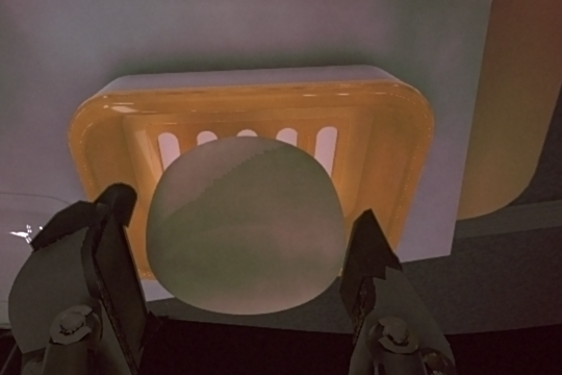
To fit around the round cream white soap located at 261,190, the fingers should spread 5.9 cm.
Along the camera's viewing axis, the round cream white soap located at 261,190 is 9.5 cm out.
